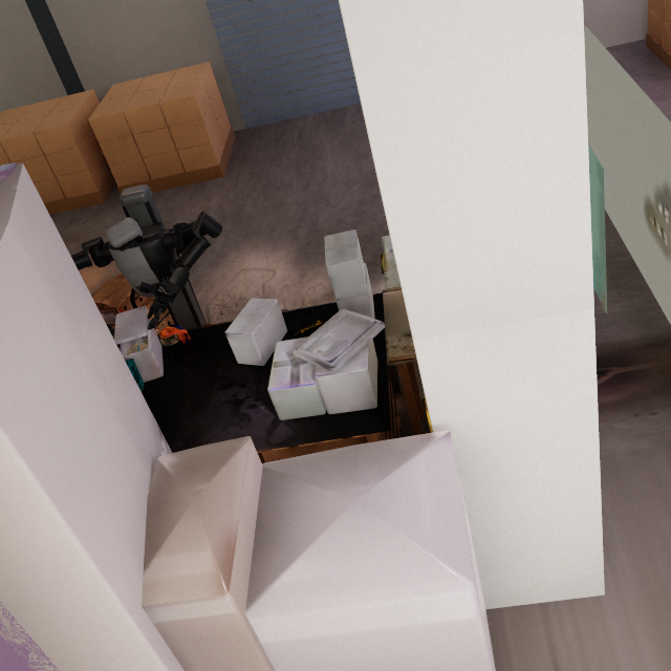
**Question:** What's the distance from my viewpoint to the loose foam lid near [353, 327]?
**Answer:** About 3.32 meters

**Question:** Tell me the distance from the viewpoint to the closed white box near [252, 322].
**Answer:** About 3.63 meters

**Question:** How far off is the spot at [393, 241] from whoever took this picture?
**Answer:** About 2.20 meters

